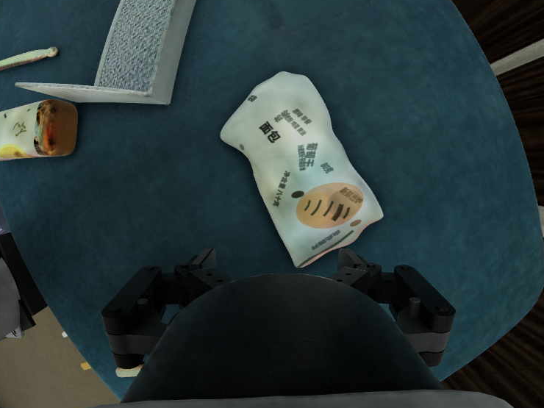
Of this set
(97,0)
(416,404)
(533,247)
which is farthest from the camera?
(533,247)

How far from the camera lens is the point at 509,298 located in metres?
0.280

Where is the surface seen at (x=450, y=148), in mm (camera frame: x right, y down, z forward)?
(199, -64, 259)

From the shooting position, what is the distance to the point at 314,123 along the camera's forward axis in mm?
234

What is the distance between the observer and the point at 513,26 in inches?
16.18

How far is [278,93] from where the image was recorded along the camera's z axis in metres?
0.233

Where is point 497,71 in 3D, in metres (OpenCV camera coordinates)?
(0.734, -0.448, 0.611)

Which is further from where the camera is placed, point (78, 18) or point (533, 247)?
point (533, 247)

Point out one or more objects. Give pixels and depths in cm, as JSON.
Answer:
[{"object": "bottle", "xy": [40, 134], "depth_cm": 19.9}, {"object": "white snack bag", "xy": [282, 159], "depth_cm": 23.4}, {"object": "drumstick", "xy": [39, 56], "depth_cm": 23.3}]

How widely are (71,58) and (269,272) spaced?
360 mm

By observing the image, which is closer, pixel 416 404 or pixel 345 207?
pixel 416 404

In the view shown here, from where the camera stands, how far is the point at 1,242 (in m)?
0.279

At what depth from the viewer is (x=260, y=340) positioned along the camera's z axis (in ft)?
0.119

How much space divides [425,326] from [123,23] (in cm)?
38.3

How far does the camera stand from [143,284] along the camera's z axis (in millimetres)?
112

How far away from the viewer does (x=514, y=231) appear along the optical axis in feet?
0.881

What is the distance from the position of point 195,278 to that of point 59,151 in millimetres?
243

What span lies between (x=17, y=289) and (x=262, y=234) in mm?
403
